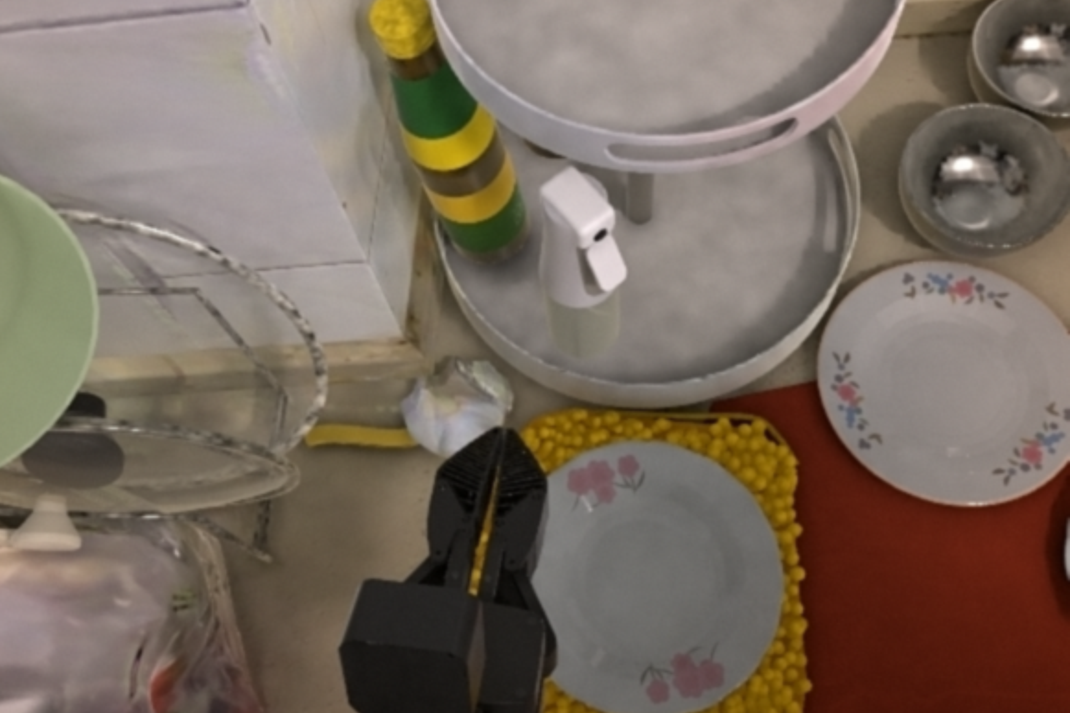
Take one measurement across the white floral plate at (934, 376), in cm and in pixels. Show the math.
Actual size ≈ 17.0 cm
Opposite edges: (943, 261), (943, 504)
Size in the image = 504 - 261 = 243 px
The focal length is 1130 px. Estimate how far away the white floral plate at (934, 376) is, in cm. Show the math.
Depth = focal length × actual size / size in the image = 1130 × 17.0 / 243 = 79.1 cm
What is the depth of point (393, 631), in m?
0.393
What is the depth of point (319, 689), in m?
0.731
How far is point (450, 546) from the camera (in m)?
0.560
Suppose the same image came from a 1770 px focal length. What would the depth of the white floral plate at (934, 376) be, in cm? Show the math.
Depth = focal length × actual size / size in the image = 1770 × 17.0 / 243 = 123.8 cm
